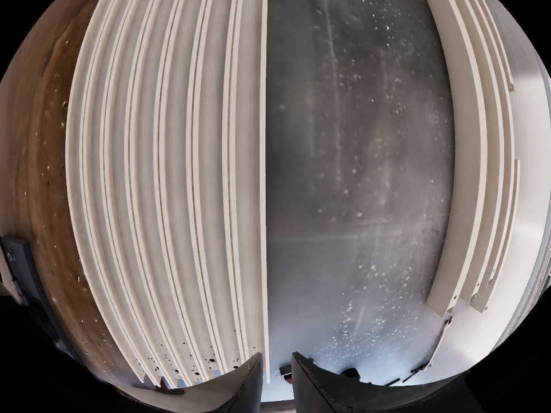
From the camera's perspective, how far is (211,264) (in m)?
0.123

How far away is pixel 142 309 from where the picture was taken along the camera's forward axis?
0.400ft

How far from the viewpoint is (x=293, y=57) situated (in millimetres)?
131

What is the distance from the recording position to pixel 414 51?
141 millimetres

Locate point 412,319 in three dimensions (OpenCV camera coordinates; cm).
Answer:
(18.8, 15.6, 21.2)

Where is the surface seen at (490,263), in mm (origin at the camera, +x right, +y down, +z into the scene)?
(332, 90, 189)

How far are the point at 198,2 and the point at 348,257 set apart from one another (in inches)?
9.21

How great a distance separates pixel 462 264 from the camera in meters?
0.158

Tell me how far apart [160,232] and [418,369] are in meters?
0.477

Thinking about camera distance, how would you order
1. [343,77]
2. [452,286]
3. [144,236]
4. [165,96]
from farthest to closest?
[452,286]
[343,77]
[144,236]
[165,96]

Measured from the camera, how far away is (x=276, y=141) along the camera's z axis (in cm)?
14.3

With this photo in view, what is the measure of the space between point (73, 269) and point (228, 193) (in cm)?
16.4

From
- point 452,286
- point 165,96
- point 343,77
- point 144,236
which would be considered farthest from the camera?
point 452,286

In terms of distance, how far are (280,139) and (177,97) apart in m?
0.076

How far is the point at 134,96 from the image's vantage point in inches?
3.49

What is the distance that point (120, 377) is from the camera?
0.472 ft

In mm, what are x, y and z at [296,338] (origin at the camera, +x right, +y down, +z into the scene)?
(21, 135, 182)

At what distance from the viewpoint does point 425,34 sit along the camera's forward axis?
13.7 cm

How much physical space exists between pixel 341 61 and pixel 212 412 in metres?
0.201

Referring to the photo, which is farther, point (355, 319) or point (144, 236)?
point (355, 319)

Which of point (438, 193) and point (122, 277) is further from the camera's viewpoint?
point (438, 193)

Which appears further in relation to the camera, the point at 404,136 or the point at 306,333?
the point at 306,333

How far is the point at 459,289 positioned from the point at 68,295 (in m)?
0.425
